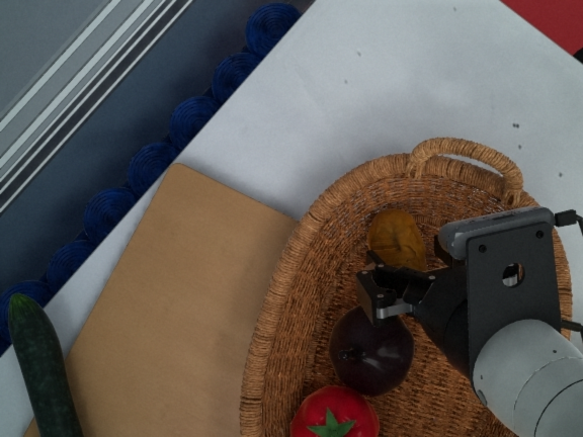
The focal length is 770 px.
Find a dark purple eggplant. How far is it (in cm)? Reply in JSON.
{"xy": [372, 353], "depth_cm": 70.7}
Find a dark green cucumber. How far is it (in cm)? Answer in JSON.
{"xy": [45, 347], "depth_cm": 75.9}
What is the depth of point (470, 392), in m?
0.774
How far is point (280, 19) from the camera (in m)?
0.998
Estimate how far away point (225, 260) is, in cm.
80.3
